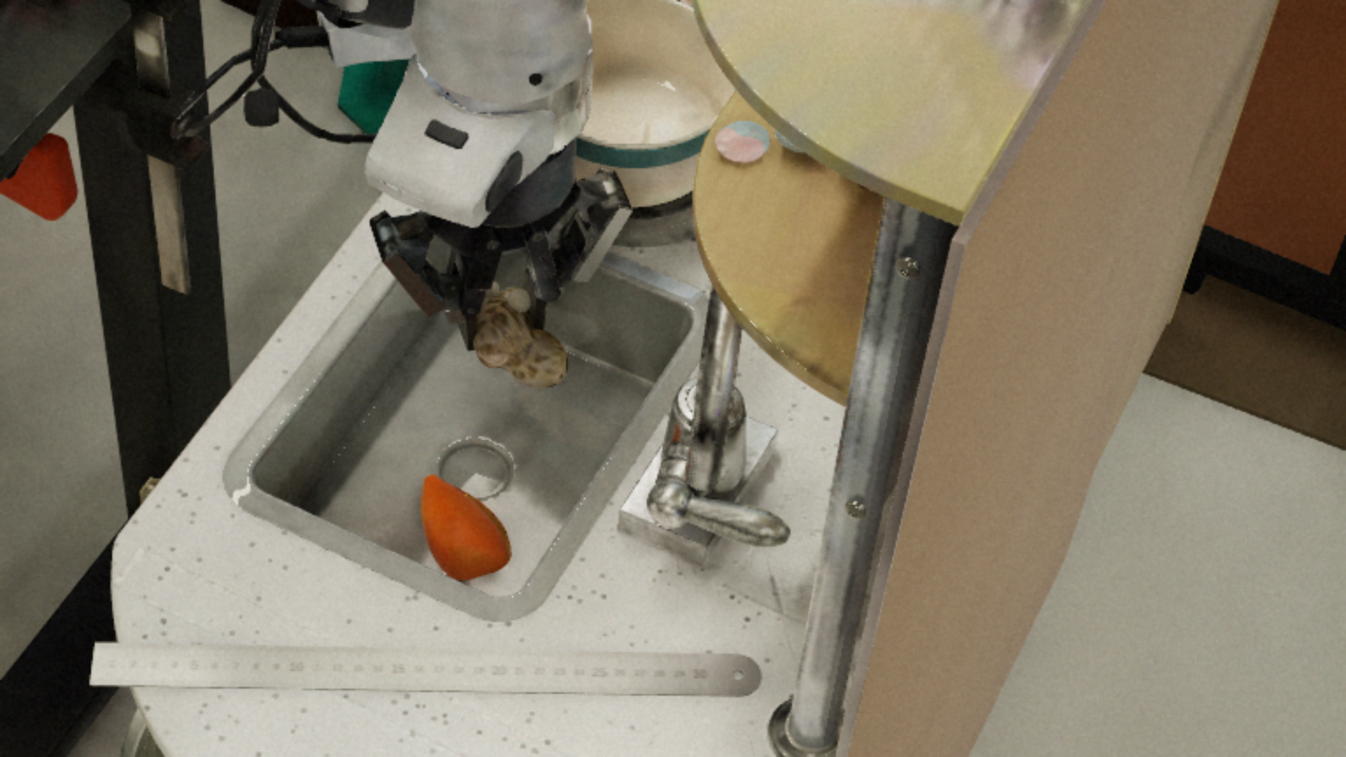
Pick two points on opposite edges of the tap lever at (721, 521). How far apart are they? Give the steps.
True size ~ 6.4 cm
Edges: (655, 483), (762, 546)
Apparent size = sqrt((762 - 655)**2 + (546 - 483)**2) = 124 px
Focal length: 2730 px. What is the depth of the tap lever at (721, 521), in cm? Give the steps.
Depth = focal length * true size / apparent size = 2730 * 6.4 / 124 = 140.9 cm
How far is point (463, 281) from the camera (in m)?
1.447
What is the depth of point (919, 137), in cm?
102.3
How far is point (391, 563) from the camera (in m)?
1.394
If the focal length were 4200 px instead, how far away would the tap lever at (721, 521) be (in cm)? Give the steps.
Depth = focal length * true size / apparent size = 4200 * 6.4 / 124 = 216.8 cm
